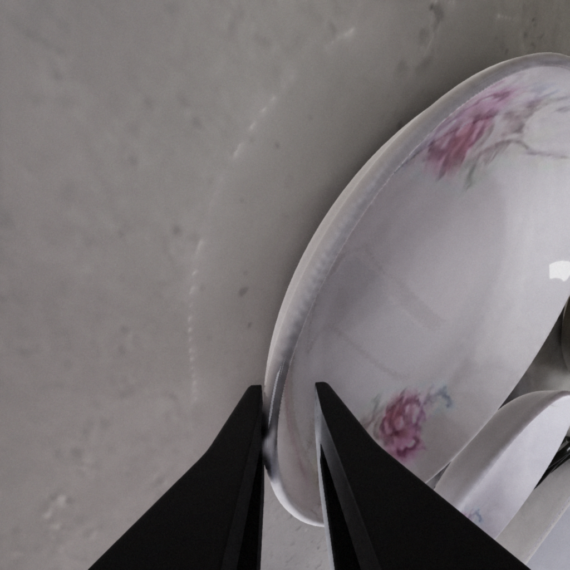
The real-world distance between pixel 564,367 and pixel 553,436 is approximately 2.2 inches.
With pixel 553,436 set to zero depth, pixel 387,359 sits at -6.5 inches.
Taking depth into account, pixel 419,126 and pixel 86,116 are 2.4 inches apart.
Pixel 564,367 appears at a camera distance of 13.6 inches.
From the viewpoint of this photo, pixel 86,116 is 2.9 inches away.
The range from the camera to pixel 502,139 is 5.3 inches.
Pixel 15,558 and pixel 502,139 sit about 6.8 inches from each other.
